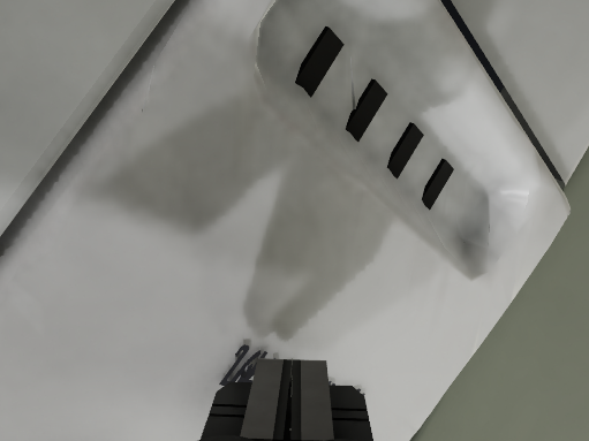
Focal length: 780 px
**Looking at this photo, what's the depth of the spot at pixel (x=211, y=59)?**
approximately 0.117 m

**What is the distance between the spot at pixel (x=131, y=202) and the spot at pixel (x=417, y=377), measured point to point?**
approximately 0.120 m

**Is the distance from the camera to the spot at pixel (x=174, y=370) greater than the distance to the spot at pixel (x=131, y=202)? True or false?**
true

**Is the spot at pixel (x=463, y=100) at less than 0.11 m from the camera? True or false?**
false

**With the spot at pixel (x=81, y=121) as zero, what's the depth of the spot at pixel (x=412, y=204)?**
approximately 0.075 m

**does the spot at pixel (x=417, y=377) exceed 0.4 m in distance from the camera
True or false?**
false

